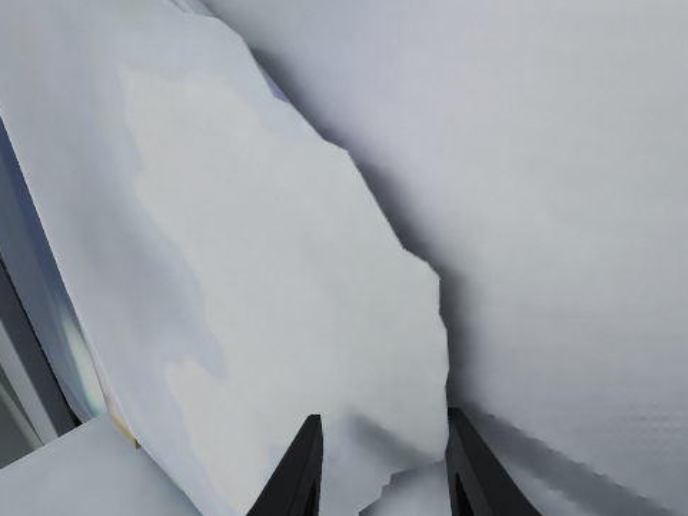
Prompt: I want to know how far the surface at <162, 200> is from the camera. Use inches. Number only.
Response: 5.8

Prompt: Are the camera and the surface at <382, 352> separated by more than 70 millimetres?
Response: yes

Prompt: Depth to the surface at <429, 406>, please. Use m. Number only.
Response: 0.097

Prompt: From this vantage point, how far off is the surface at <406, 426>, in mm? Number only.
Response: 103

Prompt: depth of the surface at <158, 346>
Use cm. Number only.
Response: 21.0

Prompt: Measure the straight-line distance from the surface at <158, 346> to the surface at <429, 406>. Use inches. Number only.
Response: 6.5

